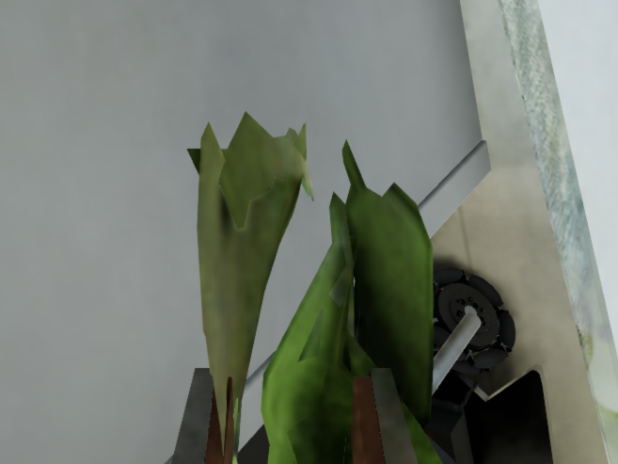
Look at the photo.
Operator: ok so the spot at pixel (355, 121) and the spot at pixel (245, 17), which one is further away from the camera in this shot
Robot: The spot at pixel (355, 121).
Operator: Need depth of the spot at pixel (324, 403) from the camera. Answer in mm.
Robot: 172 millimeters.
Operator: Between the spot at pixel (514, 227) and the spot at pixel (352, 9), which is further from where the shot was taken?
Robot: The spot at pixel (514, 227).
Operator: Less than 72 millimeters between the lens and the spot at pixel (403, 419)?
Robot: No.
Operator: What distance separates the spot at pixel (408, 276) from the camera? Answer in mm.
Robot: 141 millimeters.
